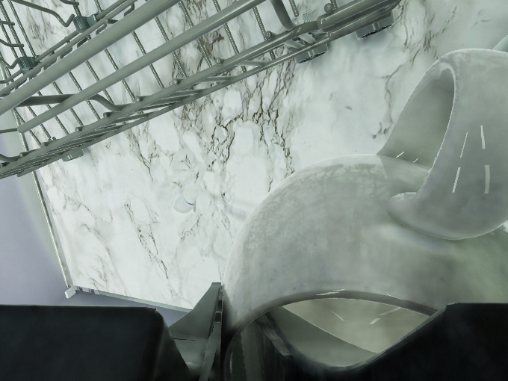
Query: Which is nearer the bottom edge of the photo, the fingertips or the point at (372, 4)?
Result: the fingertips
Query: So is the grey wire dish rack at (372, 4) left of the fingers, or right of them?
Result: right
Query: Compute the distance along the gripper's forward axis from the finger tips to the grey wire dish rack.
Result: approximately 80 mm
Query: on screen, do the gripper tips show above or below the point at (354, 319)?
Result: above
